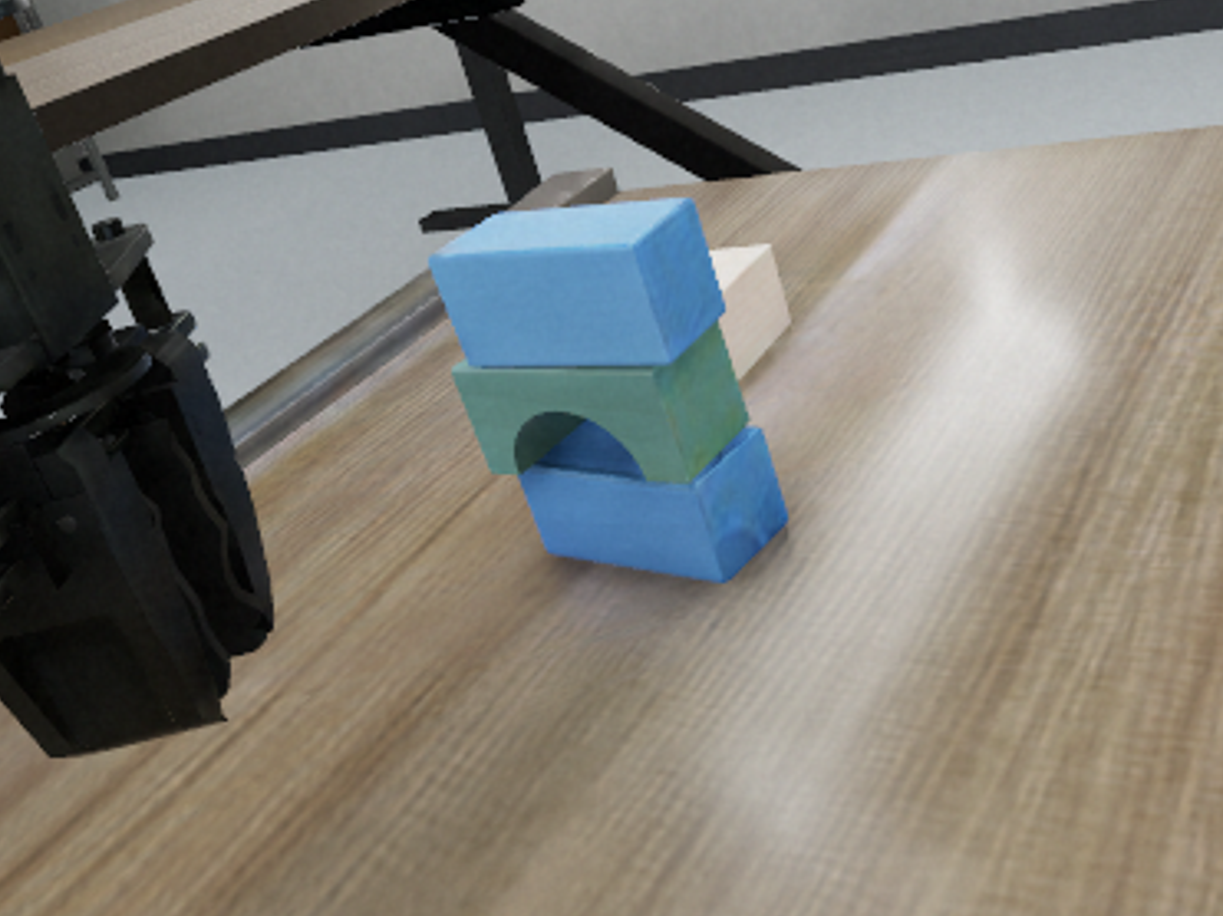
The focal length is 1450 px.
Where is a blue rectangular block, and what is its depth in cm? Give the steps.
Location: (601, 311)
Edge pixels: (445, 300), (718, 277)
Apparent size = sqrt((718 - 445)**2 + (300 - 277)**2) = 274 px
Actual size ~ 6.4 cm
Depth = focal length * actual size / apparent size = 1450 * 6.4 / 274 = 33.9 cm
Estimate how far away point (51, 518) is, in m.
0.20
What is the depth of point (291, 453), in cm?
49.2
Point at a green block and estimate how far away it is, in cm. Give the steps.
Location: (690, 433)
Edge pixels: (475, 437), (741, 395)
Apparent size = sqrt((741 - 475)**2 + (437 - 395)**2) = 269 px
Actual size ~ 6.8 cm
Depth = focal length * actual size / apparent size = 1450 * 6.8 / 269 = 36.7 cm
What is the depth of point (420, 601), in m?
0.38
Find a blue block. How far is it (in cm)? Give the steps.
Location: (674, 532)
Edge pixels: (524, 495), (784, 506)
Apparent size = sqrt((784 - 524)**2 + (506 - 495)**2) = 260 px
Actual size ~ 6.7 cm
Depth = focal length * actual size / apparent size = 1450 * 6.7 / 260 = 37.4 cm
